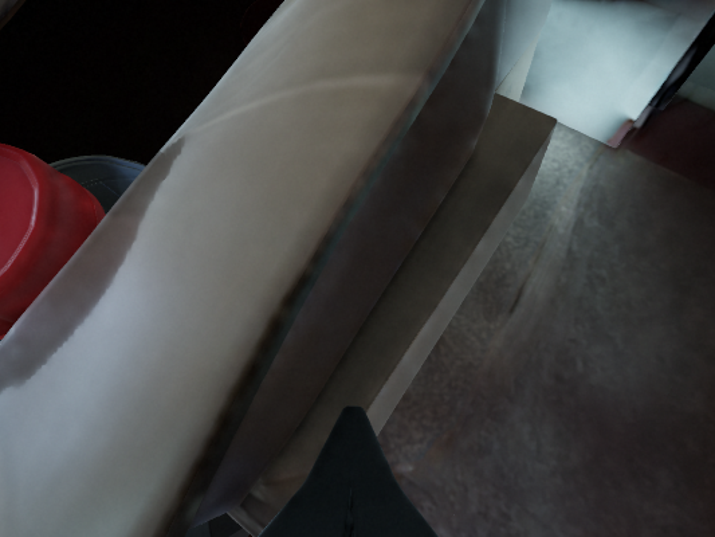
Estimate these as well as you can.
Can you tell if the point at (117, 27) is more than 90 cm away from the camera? no
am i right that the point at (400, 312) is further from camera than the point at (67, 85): yes
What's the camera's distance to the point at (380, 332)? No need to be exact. approximately 54 cm
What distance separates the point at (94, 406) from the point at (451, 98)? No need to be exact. approximately 40 cm
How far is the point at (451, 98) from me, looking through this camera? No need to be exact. approximately 41 cm
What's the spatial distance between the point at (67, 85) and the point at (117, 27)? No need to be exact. approximately 7 cm
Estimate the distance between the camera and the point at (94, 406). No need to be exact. approximately 8 cm
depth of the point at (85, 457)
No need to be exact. approximately 7 cm
